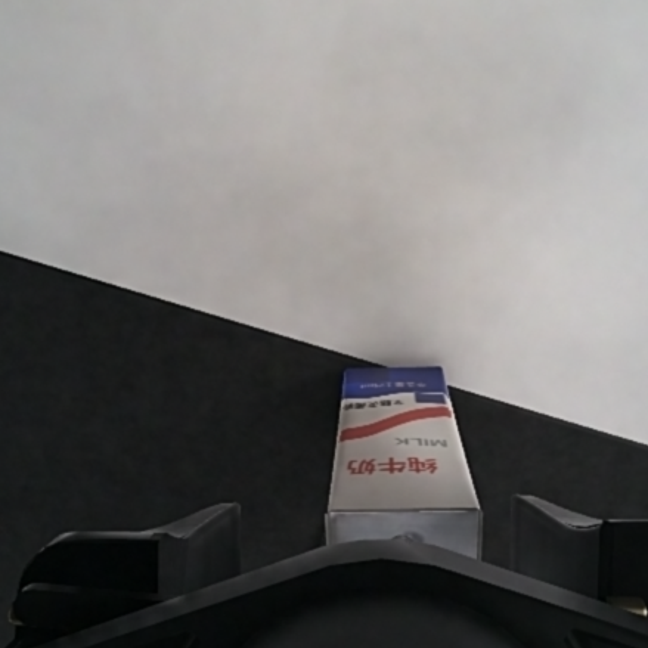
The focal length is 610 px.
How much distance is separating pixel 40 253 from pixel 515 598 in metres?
0.234

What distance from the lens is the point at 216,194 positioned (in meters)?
0.246

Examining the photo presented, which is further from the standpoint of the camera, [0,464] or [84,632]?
[0,464]

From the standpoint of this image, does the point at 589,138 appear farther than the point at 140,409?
No

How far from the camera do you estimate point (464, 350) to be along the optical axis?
0.259 metres

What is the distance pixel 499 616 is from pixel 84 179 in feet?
0.732

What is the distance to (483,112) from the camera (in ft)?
0.749

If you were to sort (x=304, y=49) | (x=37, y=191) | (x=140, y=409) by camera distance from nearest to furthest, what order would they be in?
1. (x=304, y=49)
2. (x=37, y=191)
3. (x=140, y=409)

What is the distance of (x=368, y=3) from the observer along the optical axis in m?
0.220

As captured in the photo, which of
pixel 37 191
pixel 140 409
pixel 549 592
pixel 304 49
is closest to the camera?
pixel 549 592

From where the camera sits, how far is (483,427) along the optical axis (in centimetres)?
26.9

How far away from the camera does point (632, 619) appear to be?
91 mm

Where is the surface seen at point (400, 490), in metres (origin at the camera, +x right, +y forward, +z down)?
(0.022, 0.175, 0.047)

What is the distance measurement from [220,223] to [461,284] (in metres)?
0.101

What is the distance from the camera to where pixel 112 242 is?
0.837 ft

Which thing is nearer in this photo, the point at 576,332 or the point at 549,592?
the point at 549,592

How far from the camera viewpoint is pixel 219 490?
0.288 m

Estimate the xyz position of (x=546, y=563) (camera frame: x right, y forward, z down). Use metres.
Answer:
(0.051, 0.140, 0.055)

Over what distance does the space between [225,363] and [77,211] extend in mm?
85

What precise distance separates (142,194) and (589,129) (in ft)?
0.578

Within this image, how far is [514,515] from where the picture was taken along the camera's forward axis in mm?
169

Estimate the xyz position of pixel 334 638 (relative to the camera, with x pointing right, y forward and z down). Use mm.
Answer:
(1, 78, 39)
